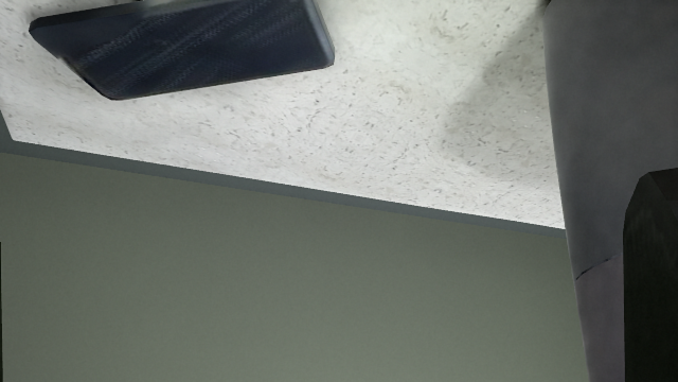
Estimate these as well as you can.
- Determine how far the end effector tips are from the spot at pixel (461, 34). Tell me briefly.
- 0.339 meters away.
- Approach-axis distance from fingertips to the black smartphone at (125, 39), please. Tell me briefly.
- Estimated 0.289 meters.
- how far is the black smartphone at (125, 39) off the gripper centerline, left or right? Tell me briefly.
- Just about 0.127 meters left.
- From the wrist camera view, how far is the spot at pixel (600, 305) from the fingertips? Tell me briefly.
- Looks like 0.234 meters.
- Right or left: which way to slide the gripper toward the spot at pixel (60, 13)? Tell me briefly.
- Should be left.
